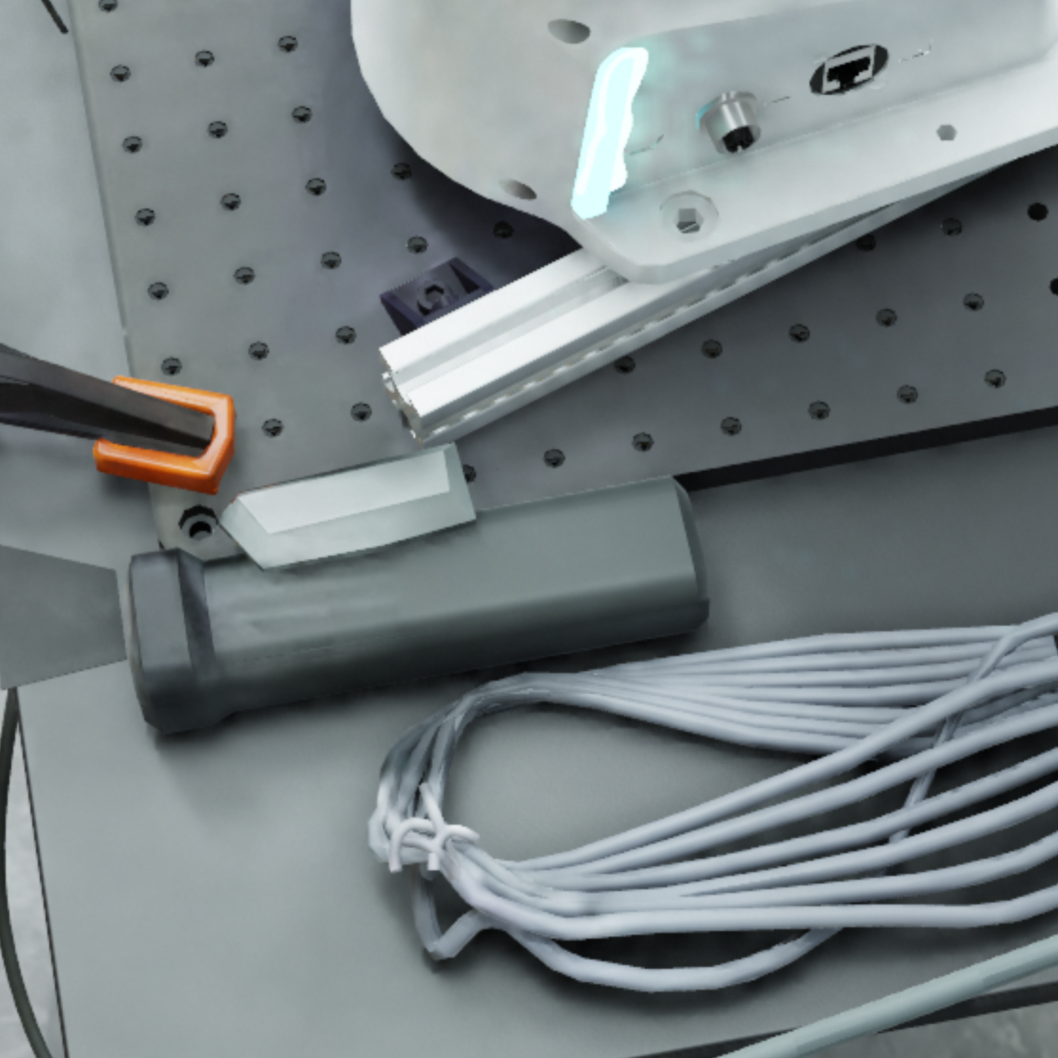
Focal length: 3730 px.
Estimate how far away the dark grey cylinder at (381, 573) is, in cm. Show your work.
True size: about 15.8 cm
Edge pixels: (125, 624), (693, 513)
Size in the image = sqrt((693 - 125)^2 + (624 - 513)^2) = 579 px
Distance from the camera = focal length * true size / size in the image = 3730 * 15.8 / 579 = 101.8 cm
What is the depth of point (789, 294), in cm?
107.6
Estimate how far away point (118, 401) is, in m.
1.04
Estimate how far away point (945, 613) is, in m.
1.04
